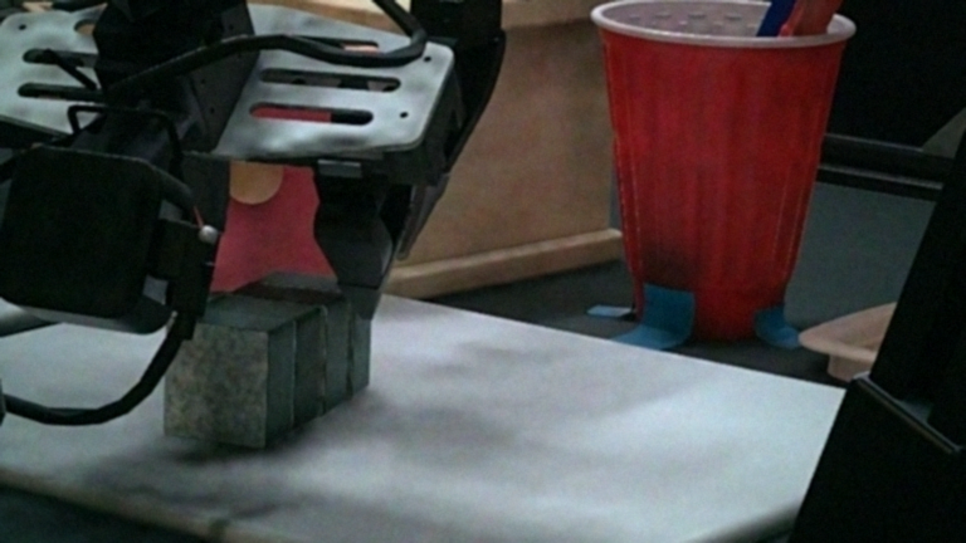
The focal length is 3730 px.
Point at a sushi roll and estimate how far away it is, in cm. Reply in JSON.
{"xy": [206, 391], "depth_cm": 118.4}
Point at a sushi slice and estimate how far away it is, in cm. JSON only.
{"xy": [327, 302], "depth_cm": 121.7}
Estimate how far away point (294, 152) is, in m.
1.113
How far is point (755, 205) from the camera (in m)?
1.365
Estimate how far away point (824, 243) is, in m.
1.570
